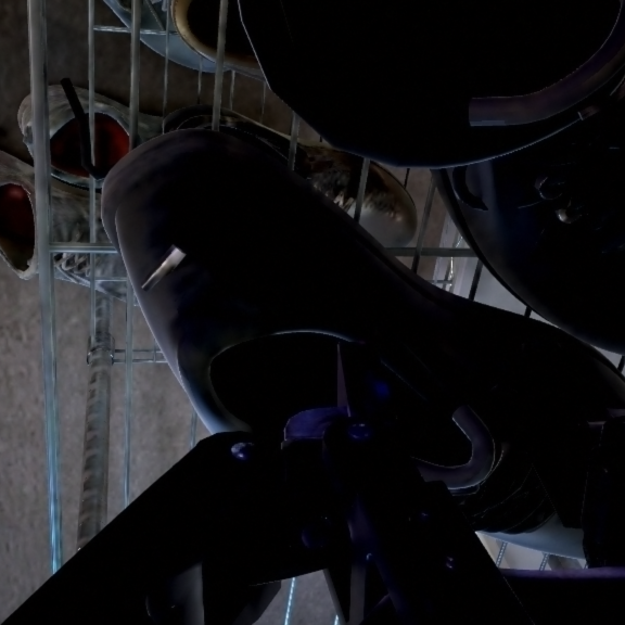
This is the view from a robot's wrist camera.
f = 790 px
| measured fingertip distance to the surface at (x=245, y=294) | 80 mm |
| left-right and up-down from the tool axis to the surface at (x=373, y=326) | 6 mm left, then 21 mm down |
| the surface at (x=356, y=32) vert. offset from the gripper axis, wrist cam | 72 mm up |
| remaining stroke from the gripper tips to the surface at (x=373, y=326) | 93 mm |
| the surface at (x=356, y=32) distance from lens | 229 mm |
